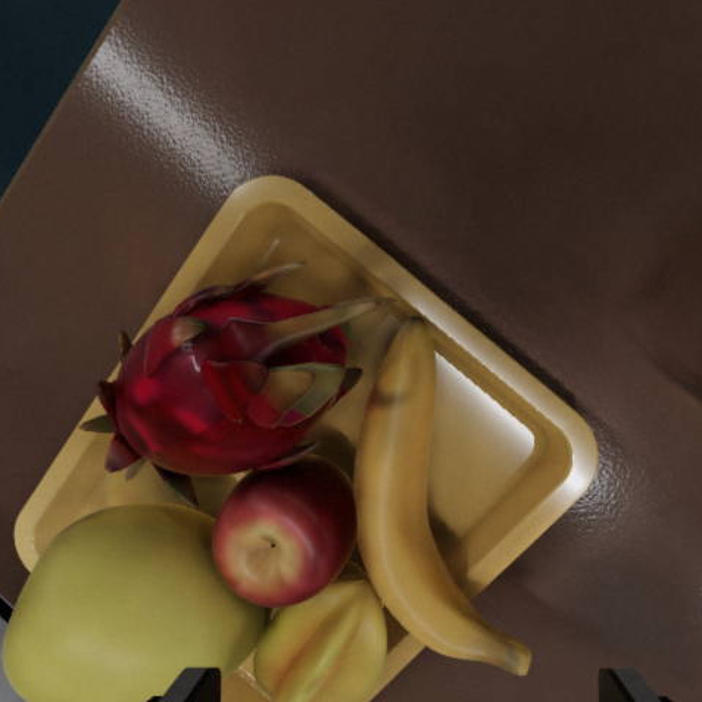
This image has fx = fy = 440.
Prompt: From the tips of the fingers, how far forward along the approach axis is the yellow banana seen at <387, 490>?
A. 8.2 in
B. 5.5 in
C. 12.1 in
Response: B

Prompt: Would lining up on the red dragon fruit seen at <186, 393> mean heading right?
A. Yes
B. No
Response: B

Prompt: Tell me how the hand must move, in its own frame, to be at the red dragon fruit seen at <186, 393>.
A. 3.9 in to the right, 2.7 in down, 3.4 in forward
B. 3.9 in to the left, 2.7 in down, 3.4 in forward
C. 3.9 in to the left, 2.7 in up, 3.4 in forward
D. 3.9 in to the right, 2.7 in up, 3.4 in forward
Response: C

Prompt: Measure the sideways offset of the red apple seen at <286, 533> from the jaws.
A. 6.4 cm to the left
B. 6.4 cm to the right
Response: A

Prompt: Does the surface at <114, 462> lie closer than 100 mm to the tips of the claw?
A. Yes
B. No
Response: B

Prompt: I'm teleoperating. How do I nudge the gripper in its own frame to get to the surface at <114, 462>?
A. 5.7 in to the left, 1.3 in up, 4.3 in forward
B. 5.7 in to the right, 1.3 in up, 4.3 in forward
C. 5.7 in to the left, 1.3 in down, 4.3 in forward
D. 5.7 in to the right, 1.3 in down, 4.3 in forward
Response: A

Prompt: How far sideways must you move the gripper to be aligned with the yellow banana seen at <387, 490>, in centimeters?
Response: 1.2 cm to the left

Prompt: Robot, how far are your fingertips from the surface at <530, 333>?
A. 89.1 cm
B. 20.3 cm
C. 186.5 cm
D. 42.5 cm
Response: B

